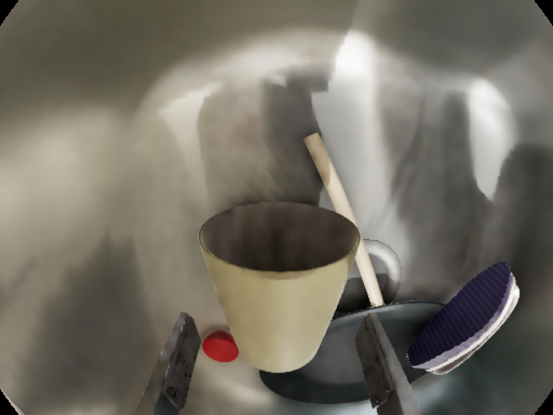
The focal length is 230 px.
From the viewpoint of this photo, the beige beaker near 277,268 is 166 mm away.
The distance from the camera to pixel 308,91 is 140 mm.
As the crow flies, the beige beaker near 277,268 to pixel 310,45 is 156 mm.
From the viewpoint of this photo, pixel 151,50 is 87 mm away.
The Euclidean distance from pixel 522,278 to the wooden stick near 340,204 measures 207 mm.
From the viewpoint of this photo, the wooden stick near 340,204 is 149 mm away.
